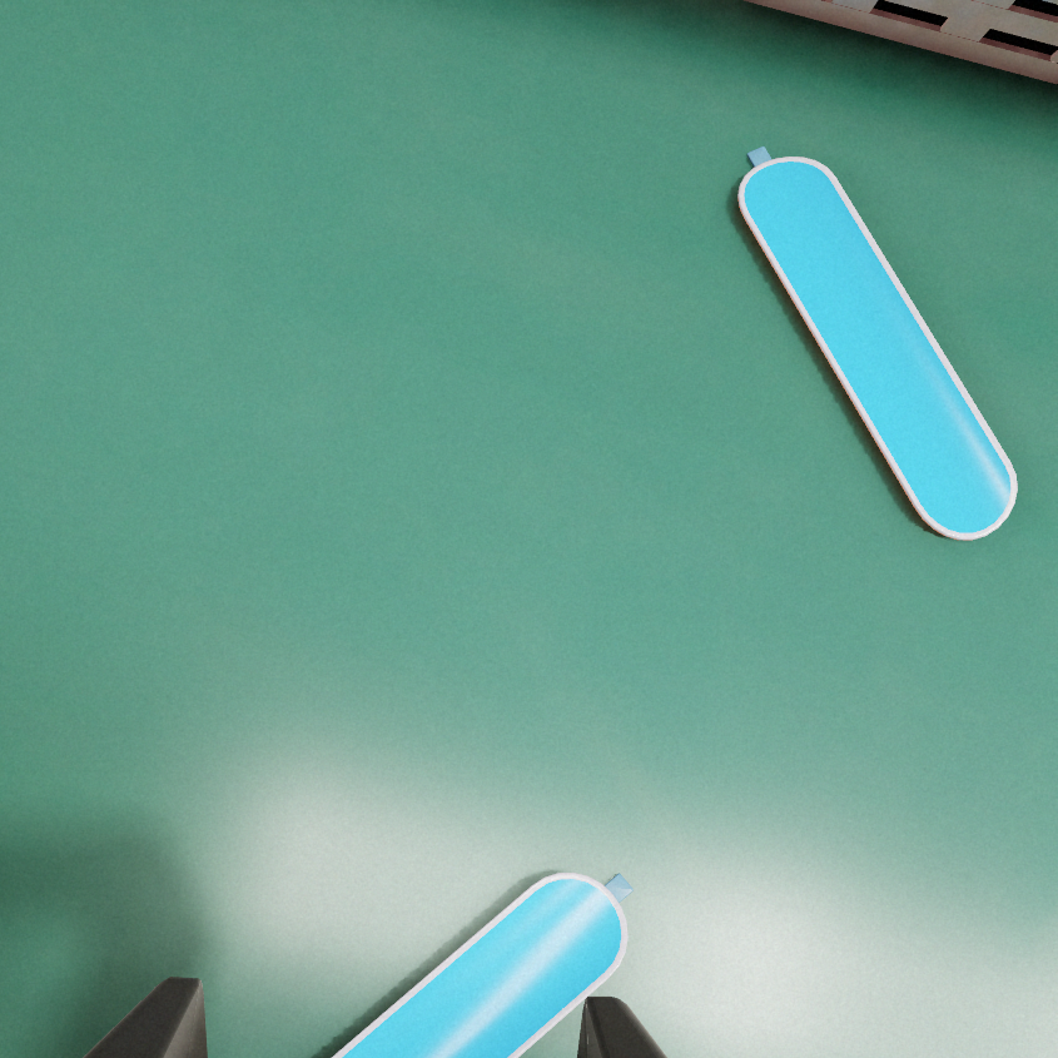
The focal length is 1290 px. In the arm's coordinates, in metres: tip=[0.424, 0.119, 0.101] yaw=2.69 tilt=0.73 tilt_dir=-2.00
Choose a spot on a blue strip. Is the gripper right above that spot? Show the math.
Blue strip: pixel (908, 433)
Where the gripper would land: (411, 1016)
Error right in the picture ≈ 0.064 m
Error up in the picture ≈ 0.080 m
Picture right, in the arm's axes = (cos(yaw), sin(yaw)) = (cos(2.69), sin(2.69)) = (-0.900, 0.436)
Picture up, in the arm's axes = (-sin(yaw), cos(yaw)) = (-0.436, -0.900)
Move = error right × picture right + error up × picture up = 0.064 × (-0.900, 0.436) + 0.080 × (-0.436, -0.900) = (-0.092, -0.044) m
Goal = tip + move = (0.424, 0.119) + (-0.092, -0.044) = (0.332, 0.075) m
Length of the move = √((-0.092)² + (-0.044)²) = 0.102 m
Lined up (within 0.02 m)? 0.102 ≥ 0.02, so no
